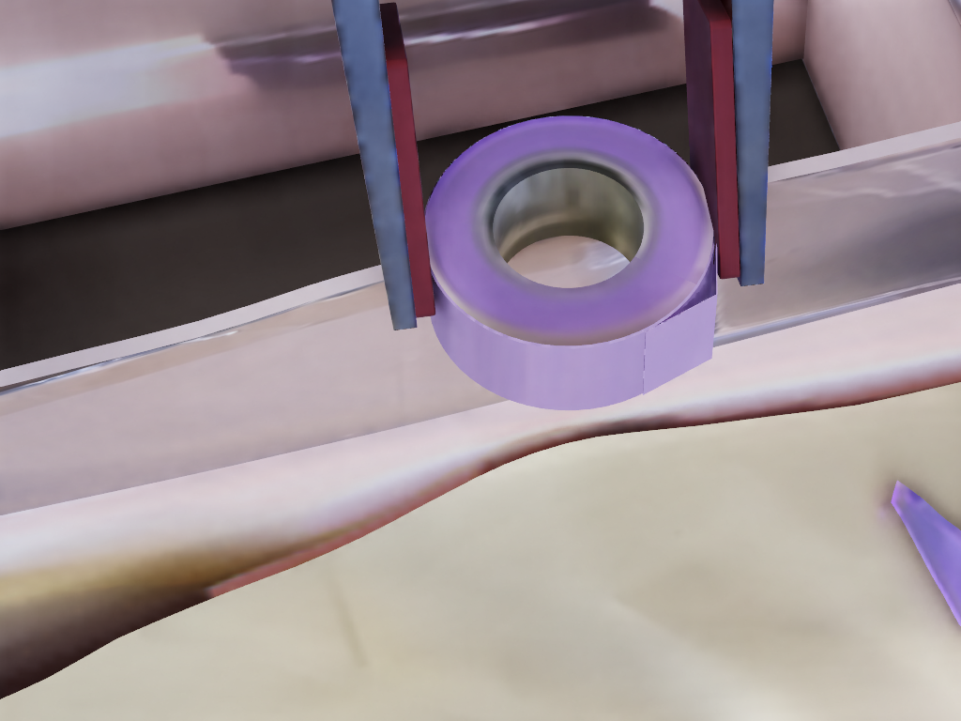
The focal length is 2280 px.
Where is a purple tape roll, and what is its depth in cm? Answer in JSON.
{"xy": [546, 189], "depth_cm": 35.3}
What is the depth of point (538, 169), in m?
0.349
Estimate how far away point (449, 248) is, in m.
0.341
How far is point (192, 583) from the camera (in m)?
0.508
